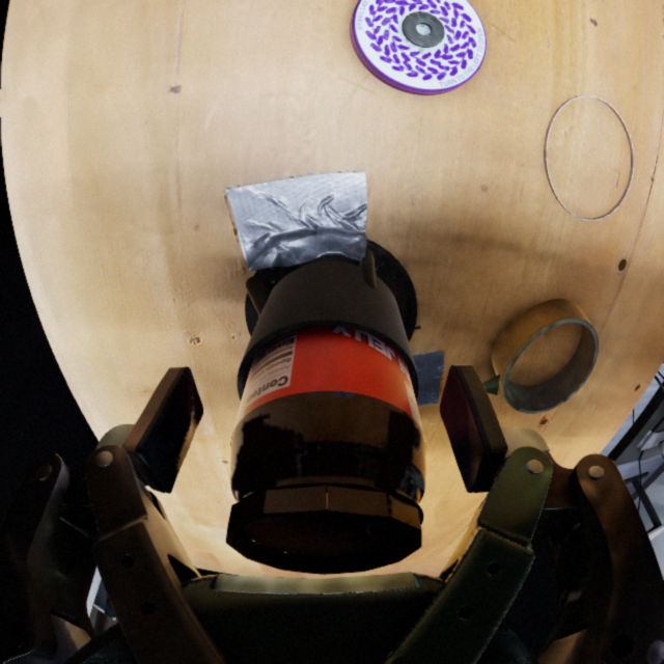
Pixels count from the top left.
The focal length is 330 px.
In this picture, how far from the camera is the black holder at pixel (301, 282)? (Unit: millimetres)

around 150 millimeters

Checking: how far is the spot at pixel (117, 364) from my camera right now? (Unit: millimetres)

around 218 millimeters

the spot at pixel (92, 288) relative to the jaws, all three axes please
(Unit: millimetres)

left by 159 millimeters; up by 1 millimeter; forward by 78 millimeters

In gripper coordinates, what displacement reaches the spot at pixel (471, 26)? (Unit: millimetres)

right by 70 millimeters; up by 143 millimeters; forward by 66 millimeters

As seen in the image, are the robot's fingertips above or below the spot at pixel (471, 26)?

below

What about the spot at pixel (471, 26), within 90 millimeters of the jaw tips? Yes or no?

no

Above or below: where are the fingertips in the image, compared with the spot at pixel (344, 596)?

above

